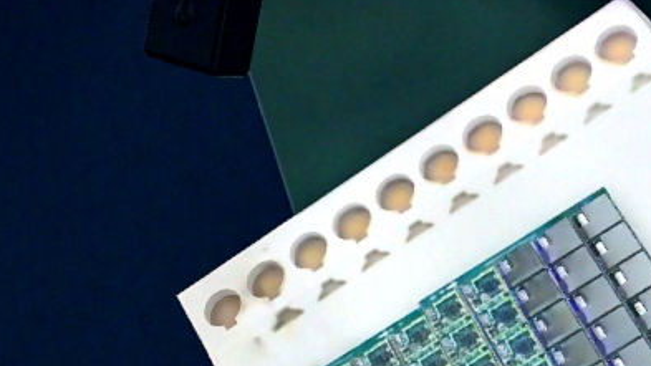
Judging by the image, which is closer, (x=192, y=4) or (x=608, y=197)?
(x=192, y=4)

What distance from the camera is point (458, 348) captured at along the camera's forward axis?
80.1 centimetres

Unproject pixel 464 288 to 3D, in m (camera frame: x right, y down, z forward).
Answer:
(0.068, 0.052, 0.814)

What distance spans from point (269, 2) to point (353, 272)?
0.213 m

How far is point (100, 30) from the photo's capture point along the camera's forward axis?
2.142 metres

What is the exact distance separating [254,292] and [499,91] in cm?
16.8

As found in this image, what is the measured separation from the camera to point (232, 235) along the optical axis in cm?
188.3

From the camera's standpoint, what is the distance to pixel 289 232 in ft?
2.906

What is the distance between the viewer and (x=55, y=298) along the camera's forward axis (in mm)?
1947

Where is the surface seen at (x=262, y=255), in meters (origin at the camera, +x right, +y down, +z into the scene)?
(-0.034, 0.039, 0.885)

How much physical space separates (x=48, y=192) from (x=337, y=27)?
1135mm

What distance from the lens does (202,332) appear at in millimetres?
877

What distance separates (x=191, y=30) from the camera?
649 millimetres

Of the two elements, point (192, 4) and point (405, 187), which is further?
point (405, 187)

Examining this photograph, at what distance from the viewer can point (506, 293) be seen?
805 mm

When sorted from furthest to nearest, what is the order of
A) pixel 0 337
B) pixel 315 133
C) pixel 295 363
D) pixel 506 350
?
pixel 0 337, pixel 315 133, pixel 295 363, pixel 506 350

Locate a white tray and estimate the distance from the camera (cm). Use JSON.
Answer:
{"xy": [265, 274], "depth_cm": 88.7}

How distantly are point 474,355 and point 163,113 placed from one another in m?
1.268
